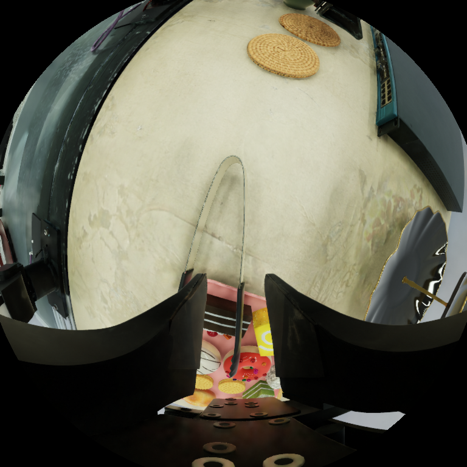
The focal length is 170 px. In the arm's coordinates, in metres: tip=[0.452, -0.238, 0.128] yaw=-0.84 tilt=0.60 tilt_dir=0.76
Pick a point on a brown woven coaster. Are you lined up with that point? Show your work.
Brown woven coaster: at (275, 48)
Going straight down, the gripper lands at: (237, 246)
Offset right in the image: about 0.051 m
Offset up in the image: about 0.262 m
Image right, in the arm's axes = (cos(yaw), sin(yaw)) = (cos(-0.84), sin(-0.84)) = (0.667, -0.745)
Image up, in the arm's axes = (-sin(yaw), cos(yaw)) = (0.745, 0.667)
Move = offset right * image right + offset up * image up = 0.051 * (0.667, -0.745) + 0.262 * (0.745, 0.667) = (0.229, 0.137) m
Goal = tip + move = (0.452, -0.238) + (0.229, 0.137) = (0.681, -0.101) m
Length of the move = sqrt(0.229^2 + 0.137^2) = 0.267 m
Lined up (within 0.02 m)? 0.267 >= 0.02, so no
